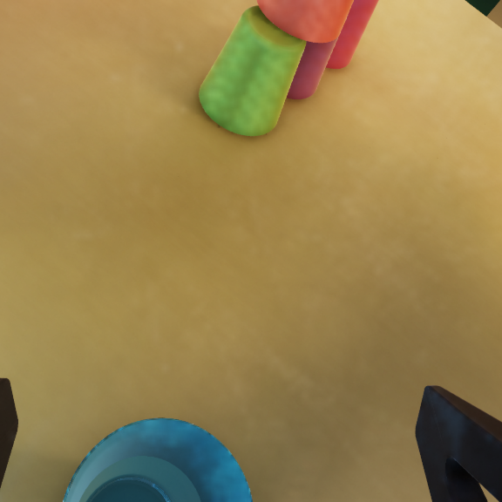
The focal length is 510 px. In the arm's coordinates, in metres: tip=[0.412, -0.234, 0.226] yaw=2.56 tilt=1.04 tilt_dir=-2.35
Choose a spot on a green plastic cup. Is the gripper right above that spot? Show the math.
Green plastic cup: pixel (258, 71)
Going straight down, the gripper lands at: (115, 488)
Gap right in the picture: about 0.072 m
Gap up in the picture: about 0.295 m
Picture right, in the arm's axes = (cos(yaw), sin(yaw)) = (cos(2.56), sin(2.56)) = (-0.836, 0.549)
Picture up, in the arm's axes = (-sin(yaw), cos(yaw)) = (-0.549, -0.836)
Move = gap right * picture right + gap up * picture up = 0.072 * (-0.836, 0.549) + 0.295 * (-0.549, -0.836) = (-0.222, -0.207) m
Goal = tip + move = (0.412, -0.234) + (-0.222, -0.207) = (0.190, -0.441) m
Distance to move = sqrt((-0.222)^2 + (-0.207)^2) = 0.304 m
Lined up (within 0.02 m)? 0.304 >= 0.02, so no
